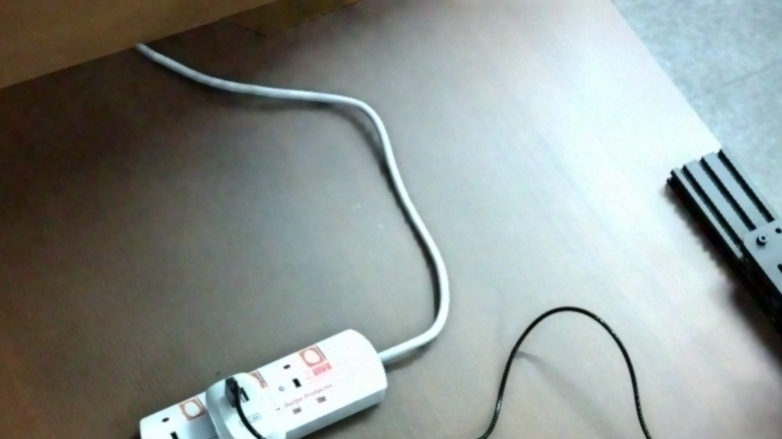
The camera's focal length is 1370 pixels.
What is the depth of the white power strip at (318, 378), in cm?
114.5
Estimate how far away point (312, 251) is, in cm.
118.8
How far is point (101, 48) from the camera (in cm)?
125.6
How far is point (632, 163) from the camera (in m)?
1.25
